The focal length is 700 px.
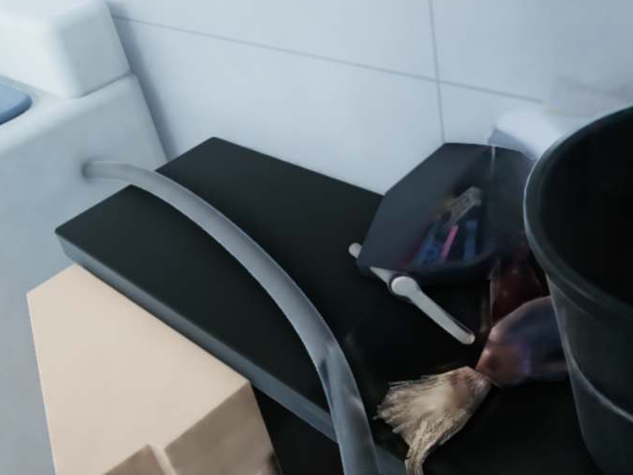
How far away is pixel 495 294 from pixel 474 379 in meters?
0.105

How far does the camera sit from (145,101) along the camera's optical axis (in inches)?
41.89

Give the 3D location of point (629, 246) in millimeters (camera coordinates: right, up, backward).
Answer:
(227, -7, -504)

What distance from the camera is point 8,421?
41.46 inches

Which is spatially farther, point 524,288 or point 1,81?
point 1,81

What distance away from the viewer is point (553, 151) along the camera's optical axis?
1.411 ft

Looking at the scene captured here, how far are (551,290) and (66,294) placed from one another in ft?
1.909

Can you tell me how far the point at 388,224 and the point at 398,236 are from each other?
0.068 ft

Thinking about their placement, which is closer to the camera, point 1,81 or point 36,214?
point 36,214

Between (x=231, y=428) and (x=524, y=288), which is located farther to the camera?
(x=231, y=428)

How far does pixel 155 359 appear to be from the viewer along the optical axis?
2.258 feet

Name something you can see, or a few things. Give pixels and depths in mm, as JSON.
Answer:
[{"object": "grey hose", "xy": [341, 408], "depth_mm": 525}, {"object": "light grey utensil", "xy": [400, 280], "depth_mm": 633}]

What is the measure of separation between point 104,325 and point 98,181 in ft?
1.158

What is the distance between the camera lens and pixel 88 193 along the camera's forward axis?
1030mm

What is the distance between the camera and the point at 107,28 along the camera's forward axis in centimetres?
98.5

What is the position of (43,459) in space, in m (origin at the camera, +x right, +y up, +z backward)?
(-0.430, -0.350, -1.118)

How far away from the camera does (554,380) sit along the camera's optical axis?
0.537 m

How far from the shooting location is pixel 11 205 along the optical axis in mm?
955
